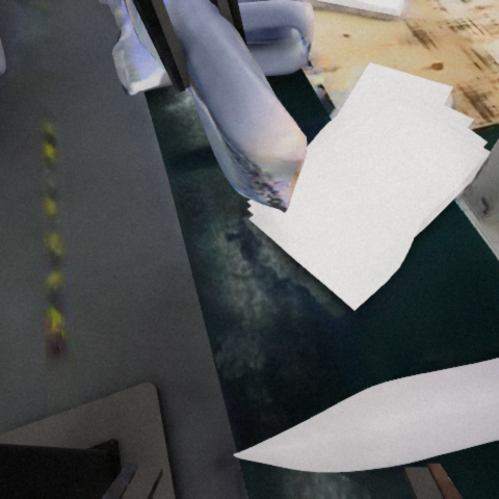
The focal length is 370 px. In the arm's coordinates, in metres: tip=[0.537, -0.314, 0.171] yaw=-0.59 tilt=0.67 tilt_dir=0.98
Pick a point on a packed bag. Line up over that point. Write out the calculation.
Packed bag: pixel (269, 152)
Spot straight below the gripper: (287, 463)
Gap right in the image ≈ -0.010 m
Gap up in the image ≈ 0.161 m
Image right, in the arm's axes = (cos(yaw), sin(yaw)) = (cos(-0.59), sin(-0.59)) = (0.831, -0.556)
Image up, in the arm's axes = (-sin(yaw), cos(yaw)) = (0.556, 0.831)
Move = gap right * image right + gap up * image up = -0.010 * (0.831, -0.556) + 0.161 * (0.556, 0.831) = (0.081, 0.139) m
New position = tip + move = (0.537, -0.314) + (0.081, 0.139) = (0.618, -0.175) m
Distance to move = sqrt(0.081^2 + 0.139^2) = 0.161 m
Lined up already (within 0.02 m)? 0.161 >= 0.02, so no
